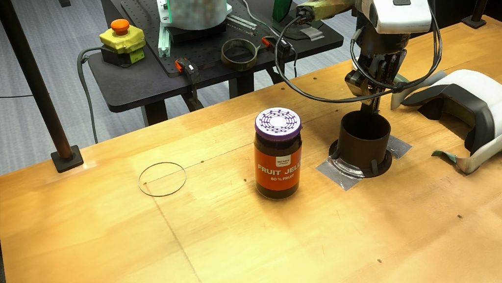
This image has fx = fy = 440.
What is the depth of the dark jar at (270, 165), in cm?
66.0
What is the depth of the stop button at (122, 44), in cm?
100.8
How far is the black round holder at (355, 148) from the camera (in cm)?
71.9
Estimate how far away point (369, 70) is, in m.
0.629
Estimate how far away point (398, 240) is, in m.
0.620
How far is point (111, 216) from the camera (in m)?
0.669
